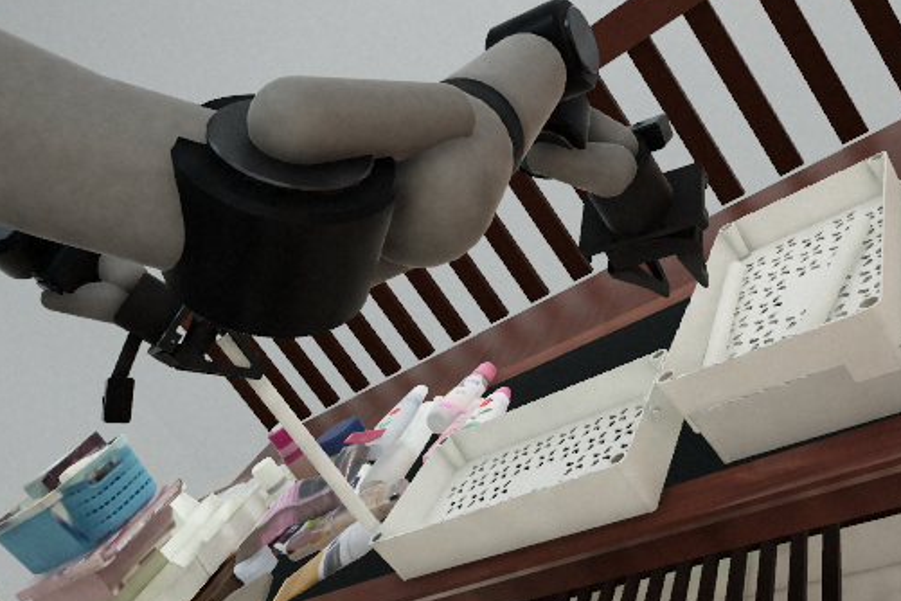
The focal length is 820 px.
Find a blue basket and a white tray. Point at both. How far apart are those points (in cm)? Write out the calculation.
Blue basket: at (29, 531), depth ≈ 110.3 cm
White tray: at (889, 393), depth ≈ 60.1 cm
Difference in the image plane ≈ 94.2 cm
Depth difference = 110.3 − 60.1 = 50.2 cm
Distance = √(difference in the image plane² + depth difference²) = √(94.2² + 50.2²) = 106.7 cm
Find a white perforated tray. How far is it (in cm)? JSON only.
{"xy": [547, 504], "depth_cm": 73.1}
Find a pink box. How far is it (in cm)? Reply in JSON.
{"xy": [142, 537], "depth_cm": 114.7}
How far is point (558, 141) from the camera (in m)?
0.570
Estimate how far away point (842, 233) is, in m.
0.817
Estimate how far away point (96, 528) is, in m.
1.080
